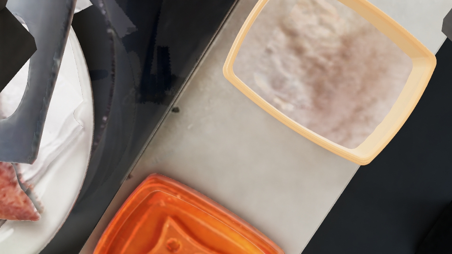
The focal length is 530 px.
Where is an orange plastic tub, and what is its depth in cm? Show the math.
Pixel: (362, 67)
Edges: (250, 12), (408, 117)
Size in the image = √((408 − 250)² + (117 − 12)²) = 190 px
True size ≈ 10.7 cm
Distance = focal length × true size ÷ size in the image = 530 × 10.7 ÷ 190 = 29.8 cm
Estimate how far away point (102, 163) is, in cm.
32.4
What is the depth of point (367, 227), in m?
0.576
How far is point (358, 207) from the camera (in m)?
0.573
